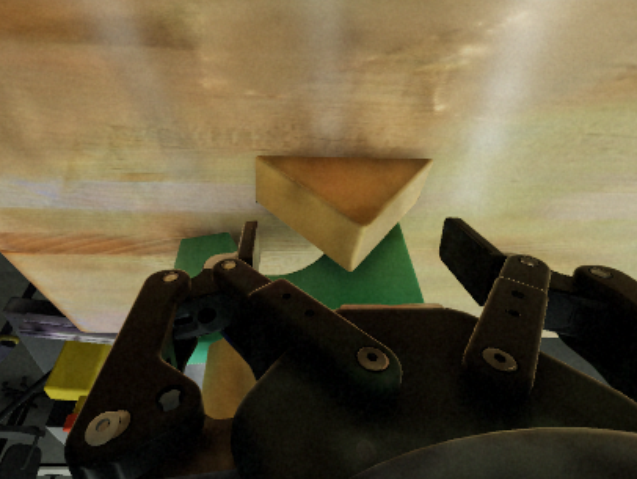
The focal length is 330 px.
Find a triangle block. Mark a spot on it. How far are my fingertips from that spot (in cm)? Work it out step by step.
Where the fingertips would meet: pixel (346, 225), depth ≈ 16.7 cm
Triangle block: pixel (345, 215), depth ≈ 15.1 cm
Forward = object depth - fingertip depth = 15.1 - 16.7 = -1.6 cm
Right of the fingertips ≈ -0.3 cm
Down from the fingertips ≈ -0.5 cm
Distance = √(forward² + right² + down²) = √((-1.6)² + (-0.3)² + (-0.5)²) = 1.7 cm
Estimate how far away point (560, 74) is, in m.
0.148
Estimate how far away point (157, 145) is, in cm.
17.7
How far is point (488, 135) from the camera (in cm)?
17.3
